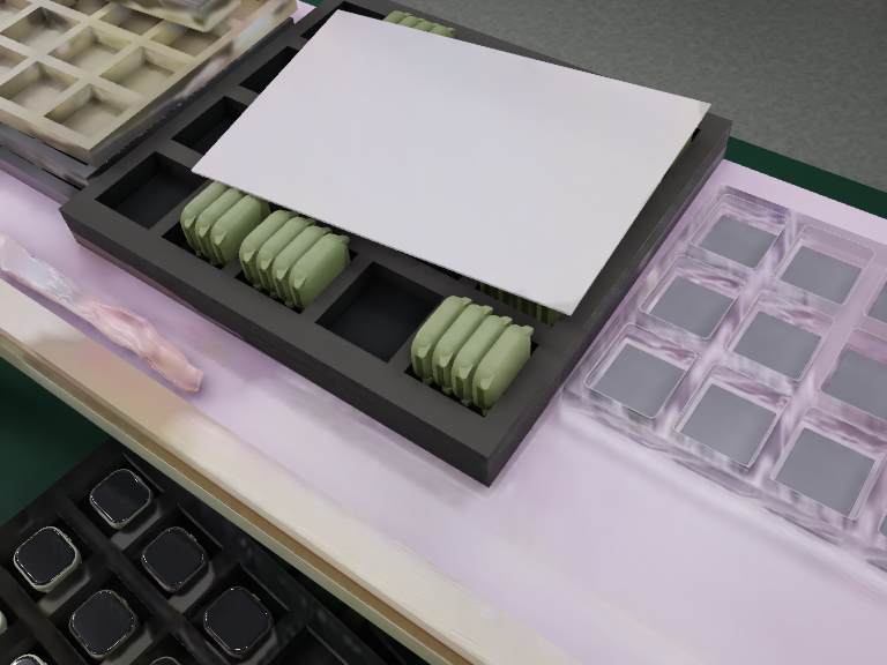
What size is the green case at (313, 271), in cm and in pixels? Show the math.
Physical span ~ 5.3 cm
Endpoints: (292, 294), (348, 237)
Span in the image = sqrt((348 - 292)**2 + (294 - 237)**2) = 80 px
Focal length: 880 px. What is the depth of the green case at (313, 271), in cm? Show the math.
Depth = focal length * physical span / span in the image = 880 * 5.3 / 80 = 58.3 cm
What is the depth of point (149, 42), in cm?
72.8
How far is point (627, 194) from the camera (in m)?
0.575
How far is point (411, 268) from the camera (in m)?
0.580
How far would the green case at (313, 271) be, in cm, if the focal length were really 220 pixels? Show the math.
Depth = focal length * physical span / span in the image = 220 * 5.3 / 80 = 14.6 cm
